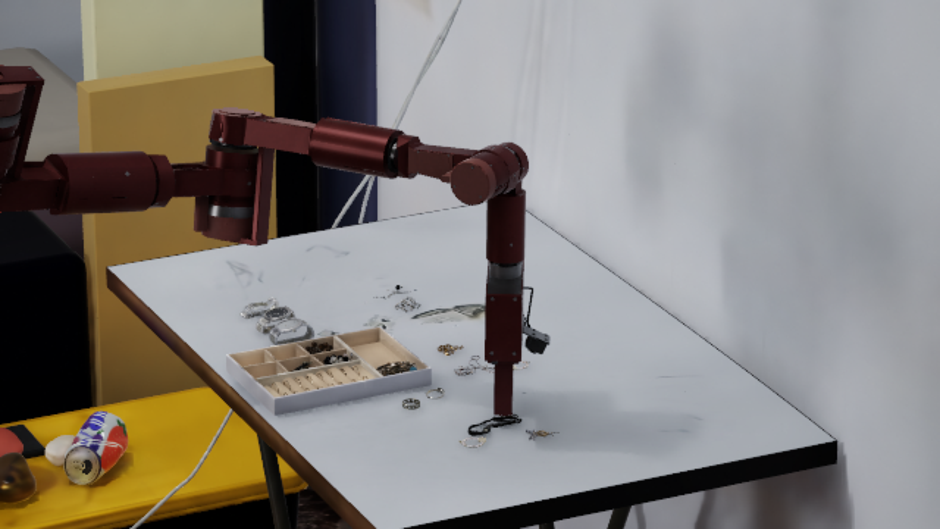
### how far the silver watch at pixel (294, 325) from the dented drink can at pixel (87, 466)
0.68 m.

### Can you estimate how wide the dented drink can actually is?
0.07 m.

